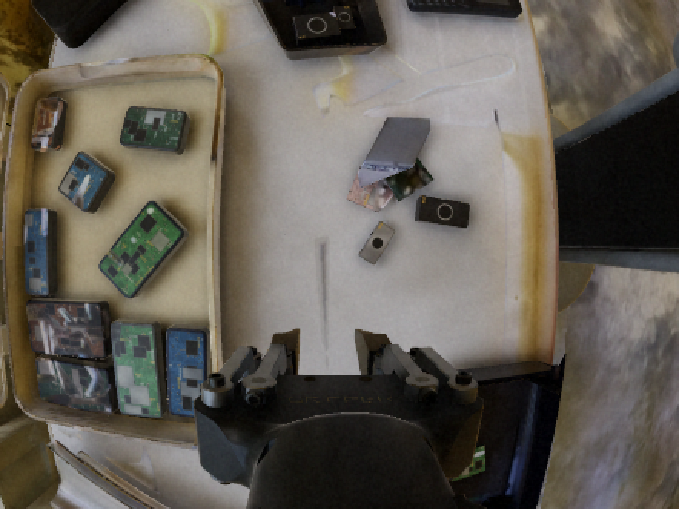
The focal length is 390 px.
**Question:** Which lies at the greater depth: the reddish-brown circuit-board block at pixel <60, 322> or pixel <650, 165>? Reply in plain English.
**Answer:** Pixel <650, 165>.

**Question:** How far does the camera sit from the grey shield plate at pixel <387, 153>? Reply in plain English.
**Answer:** The depth is 29.7 cm.

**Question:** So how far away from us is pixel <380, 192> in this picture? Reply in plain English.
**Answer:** That's 30.1 cm.

